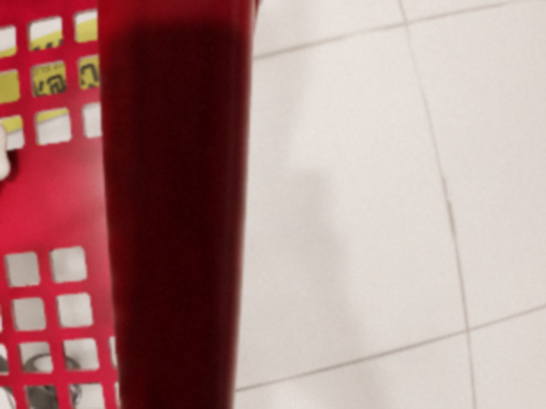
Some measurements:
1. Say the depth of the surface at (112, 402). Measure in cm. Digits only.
30.0
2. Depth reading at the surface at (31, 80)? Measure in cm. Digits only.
29.4
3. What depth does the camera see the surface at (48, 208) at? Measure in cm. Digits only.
29.6
